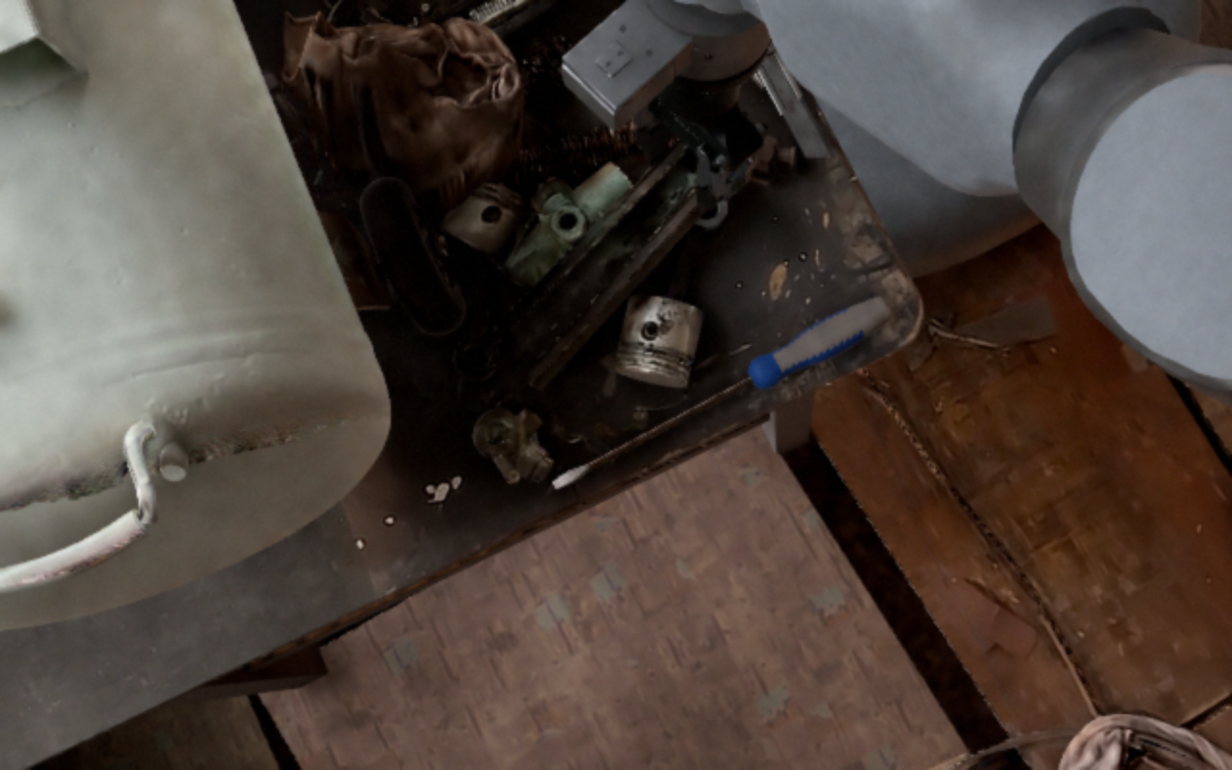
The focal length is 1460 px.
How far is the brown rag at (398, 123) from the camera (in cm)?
96.9
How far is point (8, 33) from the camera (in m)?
0.666
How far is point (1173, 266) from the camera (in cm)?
39.7
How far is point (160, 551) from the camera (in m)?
0.750
